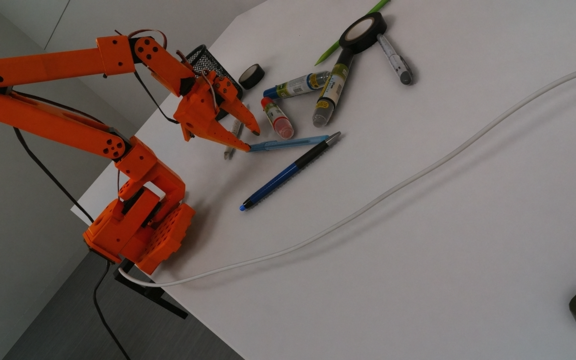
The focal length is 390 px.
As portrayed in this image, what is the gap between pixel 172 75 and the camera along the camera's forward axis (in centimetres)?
40.9

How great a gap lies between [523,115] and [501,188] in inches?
2.54

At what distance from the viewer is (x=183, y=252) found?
46.4cm

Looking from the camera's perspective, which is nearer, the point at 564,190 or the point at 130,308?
the point at 564,190

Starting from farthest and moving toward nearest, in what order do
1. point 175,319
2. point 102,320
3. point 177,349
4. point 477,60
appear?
point 175,319 → point 177,349 → point 102,320 → point 477,60

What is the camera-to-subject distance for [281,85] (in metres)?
0.549

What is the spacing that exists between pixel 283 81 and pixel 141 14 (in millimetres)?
1196

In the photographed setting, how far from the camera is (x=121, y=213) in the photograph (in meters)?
0.436

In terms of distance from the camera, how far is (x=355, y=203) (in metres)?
0.329

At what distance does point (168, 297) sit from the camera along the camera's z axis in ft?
6.073

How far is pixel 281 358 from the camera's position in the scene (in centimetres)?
27.6

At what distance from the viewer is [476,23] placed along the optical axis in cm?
38.4

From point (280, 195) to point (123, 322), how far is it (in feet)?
6.208

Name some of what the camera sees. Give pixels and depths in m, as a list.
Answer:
- black mesh pen holder (203, 50): 0.636 m
- blue black pen (278, 181): 0.416 m
- red-capped marker (274, 113): 0.499 m
- black-capped marker (323, 107): 0.433 m
- blue-capped marker (304, 85): 0.511 m

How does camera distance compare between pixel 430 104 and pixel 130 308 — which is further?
pixel 130 308

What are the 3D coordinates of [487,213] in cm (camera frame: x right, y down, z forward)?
(12.6, 2.1, 24.6)

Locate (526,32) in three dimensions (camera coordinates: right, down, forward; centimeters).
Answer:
(20.2, -12.5, 33.0)

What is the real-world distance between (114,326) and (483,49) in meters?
2.151
